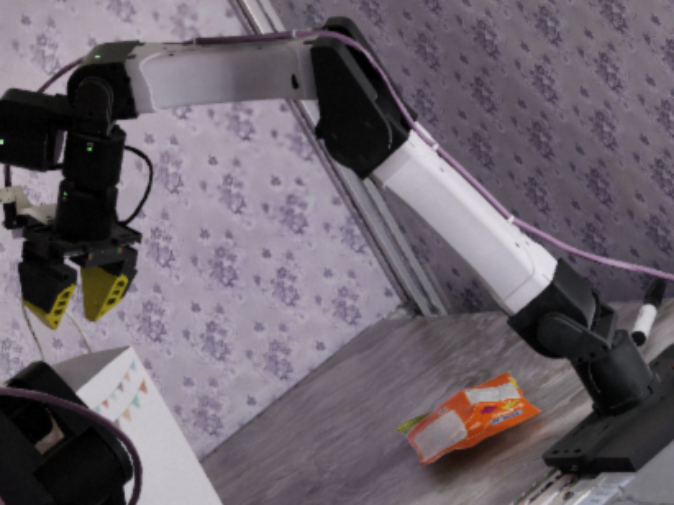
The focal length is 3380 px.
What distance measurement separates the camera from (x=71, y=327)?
3814 millimetres

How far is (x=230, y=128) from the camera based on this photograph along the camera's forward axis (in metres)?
3.94

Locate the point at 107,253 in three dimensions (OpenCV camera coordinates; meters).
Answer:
(-0.221, 0.001, 3.256)

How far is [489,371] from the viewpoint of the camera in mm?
3622

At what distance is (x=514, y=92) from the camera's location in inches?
145.54

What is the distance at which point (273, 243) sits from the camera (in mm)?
3962

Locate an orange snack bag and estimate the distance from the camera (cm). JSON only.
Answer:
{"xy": [473, 405], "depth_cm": 343.7}

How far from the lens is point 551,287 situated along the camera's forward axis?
125.05 inches

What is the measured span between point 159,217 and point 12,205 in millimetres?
594

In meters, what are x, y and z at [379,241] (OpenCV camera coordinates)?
(0.050, -0.013, 4.009)

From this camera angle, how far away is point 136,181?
152.42 inches

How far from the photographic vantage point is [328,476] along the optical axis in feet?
11.76
